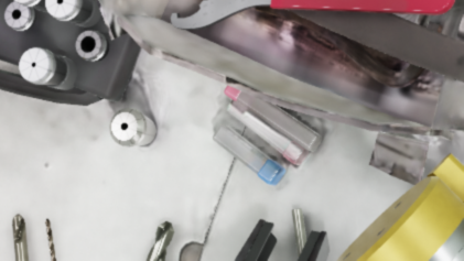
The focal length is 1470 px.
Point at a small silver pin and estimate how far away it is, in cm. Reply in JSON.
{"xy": [295, 215], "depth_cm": 116.1}
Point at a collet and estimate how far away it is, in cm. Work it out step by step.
Location: (30, 68)
Endpoints: (18, 66), (66, 66)
Apparent size = 66 - 18 = 48 px
Real size ~ 4.1 cm
Depth = focal length * real size / apparent size = 1470 * 4.1 / 48 = 125.6 cm
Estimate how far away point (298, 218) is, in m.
1.160
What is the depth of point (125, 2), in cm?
120.3
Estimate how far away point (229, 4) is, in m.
1.195
